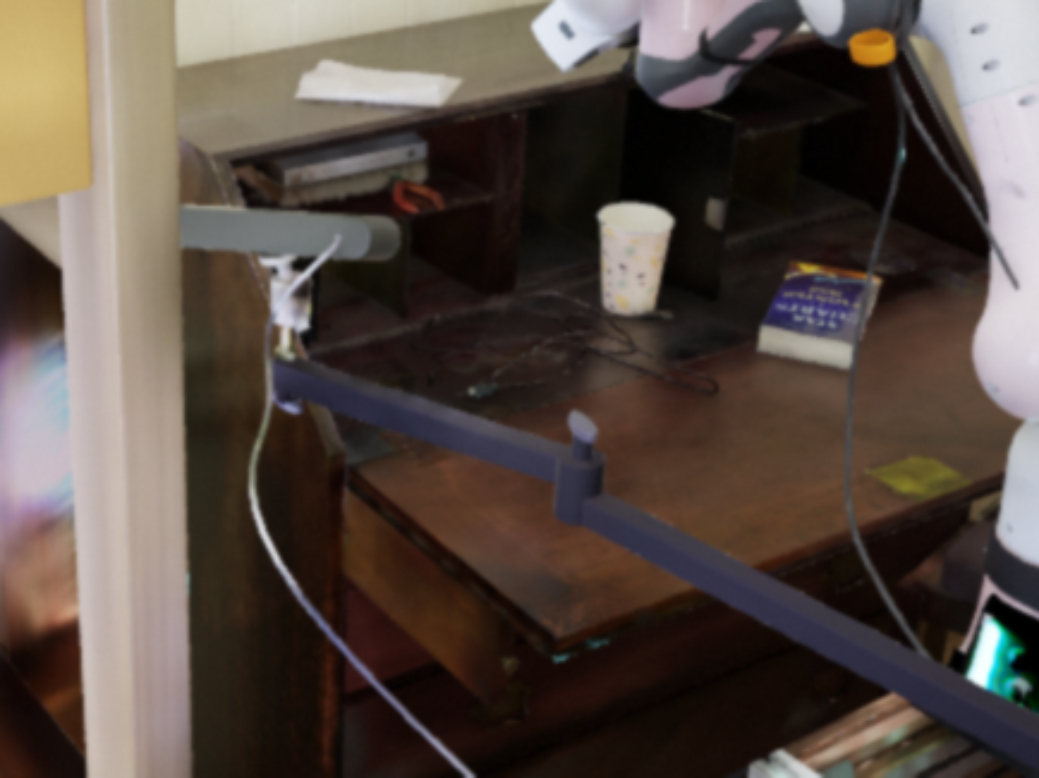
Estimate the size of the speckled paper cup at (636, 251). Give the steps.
Physical span ~ 13.0 cm
Endpoints: (636, 203), (636, 312)
Span in pixels = 312 - 203 = 109 px
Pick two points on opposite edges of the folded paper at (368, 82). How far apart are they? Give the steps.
Physical span ~ 17.2 cm
Endpoints: (301, 78), (454, 88)
Span in pixels = sqrt((454 - 301)**2 + (88 - 78)**2) = 153 px
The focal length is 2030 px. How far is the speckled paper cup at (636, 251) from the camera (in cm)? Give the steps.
Depth = focal length * physical span / span in pixels = 2030 * 13.0 / 109 = 242.1 cm
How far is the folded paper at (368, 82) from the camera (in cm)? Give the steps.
Depth = focal length * physical span / span in pixels = 2030 * 17.2 / 153 = 228.2 cm
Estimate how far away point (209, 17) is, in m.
2.355
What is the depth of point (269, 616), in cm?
218.6
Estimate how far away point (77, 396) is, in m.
1.128
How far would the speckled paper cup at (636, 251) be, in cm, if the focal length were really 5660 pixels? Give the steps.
Depth = focal length * physical span / span in pixels = 5660 * 13.0 / 109 = 675.0 cm
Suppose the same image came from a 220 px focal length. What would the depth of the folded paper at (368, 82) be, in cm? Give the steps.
Depth = focal length * physical span / span in pixels = 220 * 17.2 / 153 = 24.7 cm
